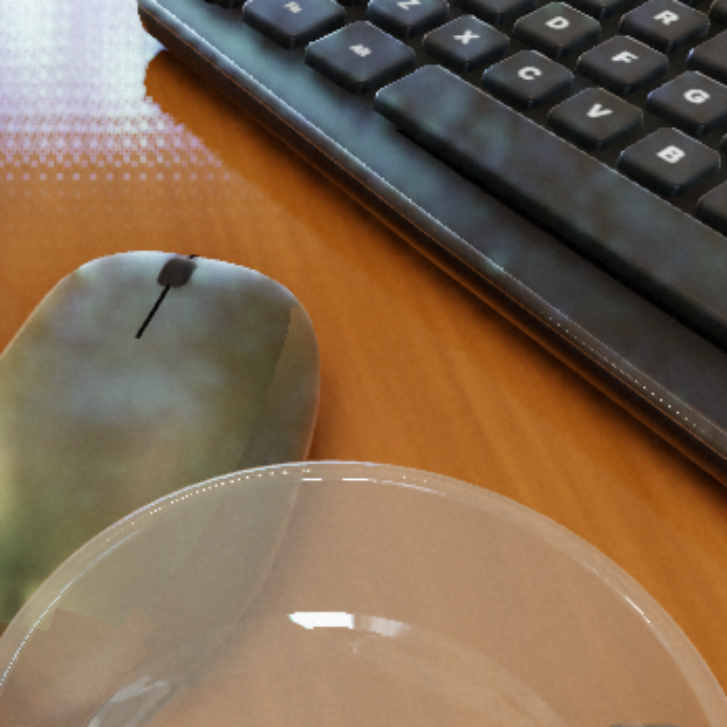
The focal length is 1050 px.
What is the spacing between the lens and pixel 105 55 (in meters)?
0.273

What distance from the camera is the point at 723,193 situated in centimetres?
21.1

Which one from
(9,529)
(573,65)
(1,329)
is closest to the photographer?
(9,529)

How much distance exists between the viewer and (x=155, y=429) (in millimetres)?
146

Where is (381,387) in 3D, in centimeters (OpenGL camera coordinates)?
(0.3, -0.5, -19.3)

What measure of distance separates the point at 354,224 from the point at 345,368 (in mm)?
44

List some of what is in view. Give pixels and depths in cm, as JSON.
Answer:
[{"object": "black keyboard", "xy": [450, 13], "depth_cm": 26.1}]

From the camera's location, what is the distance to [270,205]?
9.10 inches

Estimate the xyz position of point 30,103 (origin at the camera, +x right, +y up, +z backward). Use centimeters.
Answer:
(-8.1, 6.2, -25.5)

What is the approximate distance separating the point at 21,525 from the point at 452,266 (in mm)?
105

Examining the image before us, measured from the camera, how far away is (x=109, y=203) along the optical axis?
0.228 metres

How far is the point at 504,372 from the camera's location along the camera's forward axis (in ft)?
0.651

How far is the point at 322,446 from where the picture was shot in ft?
0.597

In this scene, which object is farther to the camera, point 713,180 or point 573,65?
point 573,65

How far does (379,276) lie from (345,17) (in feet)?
0.247

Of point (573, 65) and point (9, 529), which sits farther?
point (573, 65)

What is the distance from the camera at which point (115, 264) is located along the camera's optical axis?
17.9cm

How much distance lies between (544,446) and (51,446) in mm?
86
